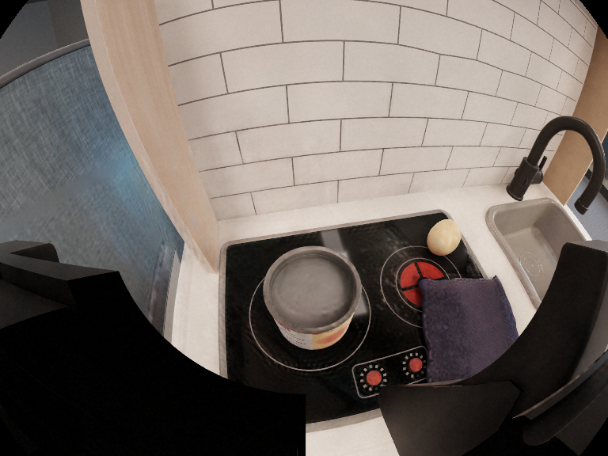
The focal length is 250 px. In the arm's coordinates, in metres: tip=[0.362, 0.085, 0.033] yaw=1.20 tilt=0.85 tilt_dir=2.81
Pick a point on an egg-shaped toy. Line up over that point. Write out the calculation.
Egg-shaped toy: pixel (450, 239)
Spot straight below the gripper: (310, 399)
Error right in the picture: about 0.137 m
Error up in the picture: about 0.124 m
Picture right, in the arm's axes = (cos(yaw), sin(yaw)) = (cos(1.20), sin(1.20)) = (0.362, 0.932)
Picture up, in the arm's axes = (-sin(yaw), cos(yaw)) = (-0.932, 0.362)
Move = error right * picture right + error up * picture up = 0.137 * (0.362, 0.932) + 0.124 * (-0.932, 0.362) = (-0.066, 0.173) m
Target = tip + move = (0.362, 0.085) + (-0.066, 0.173) = (0.296, 0.258) m
Distance to move = sqrt((-0.066)^2 + 0.173^2) = 0.185 m
Lined up before the move (within 0.02 m)? 0.185 >= 0.02, so no
